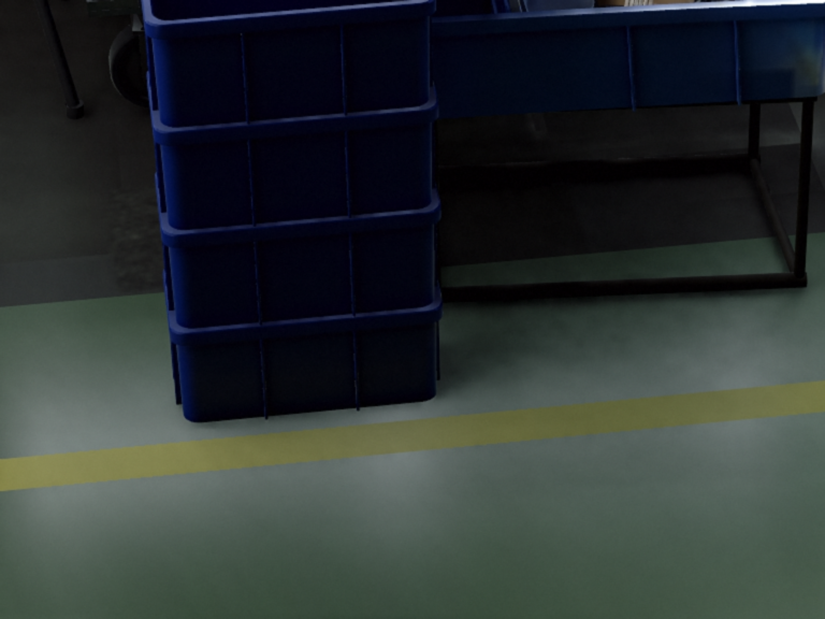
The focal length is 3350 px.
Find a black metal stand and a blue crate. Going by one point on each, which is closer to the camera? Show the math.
Black metal stand: pixel (727, 159), depth ~ 490.5 cm
Blue crate: pixel (235, 377), depth ~ 441.2 cm
Comparison: 441.2 < 490.5
Answer: blue crate
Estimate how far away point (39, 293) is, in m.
4.702
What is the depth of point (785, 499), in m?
4.288
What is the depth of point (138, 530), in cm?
426.8
